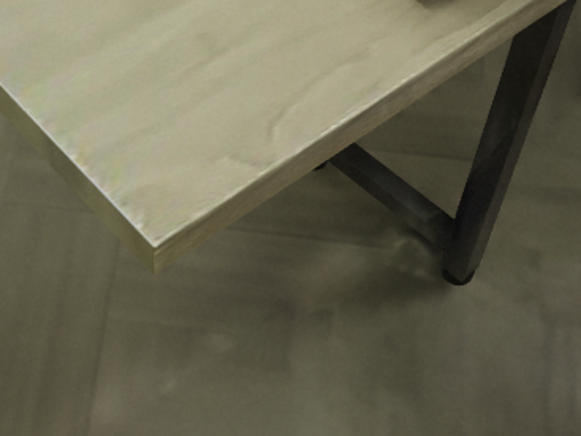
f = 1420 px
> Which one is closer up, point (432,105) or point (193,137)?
point (193,137)
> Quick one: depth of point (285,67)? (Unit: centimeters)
89 cm
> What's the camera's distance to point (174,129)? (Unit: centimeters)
85 cm
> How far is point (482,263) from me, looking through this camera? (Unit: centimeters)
166 cm
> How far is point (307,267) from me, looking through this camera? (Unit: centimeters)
164 cm
